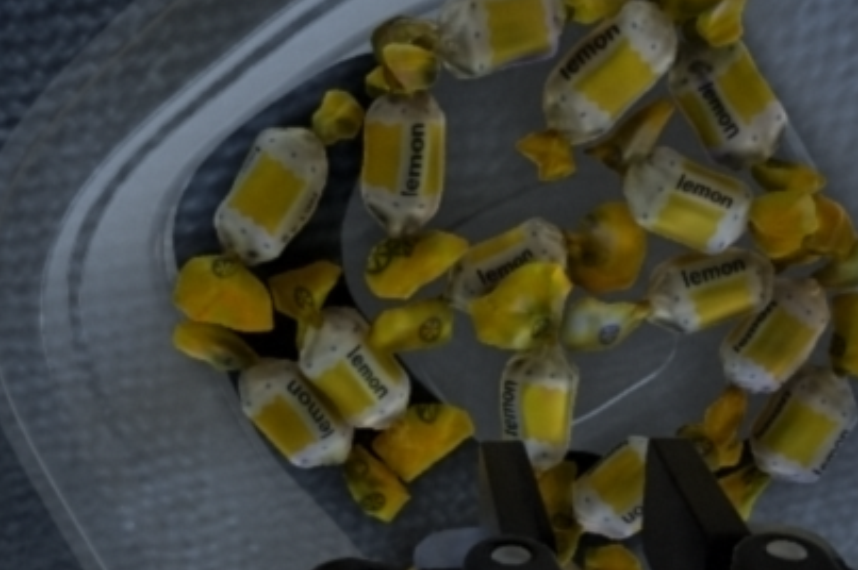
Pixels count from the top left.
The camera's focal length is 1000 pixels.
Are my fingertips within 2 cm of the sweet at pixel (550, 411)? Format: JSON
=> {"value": false}
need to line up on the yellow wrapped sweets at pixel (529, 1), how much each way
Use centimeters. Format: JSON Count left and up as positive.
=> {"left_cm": 1, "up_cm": 8}
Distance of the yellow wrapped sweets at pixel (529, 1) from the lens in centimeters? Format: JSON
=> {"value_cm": 18}
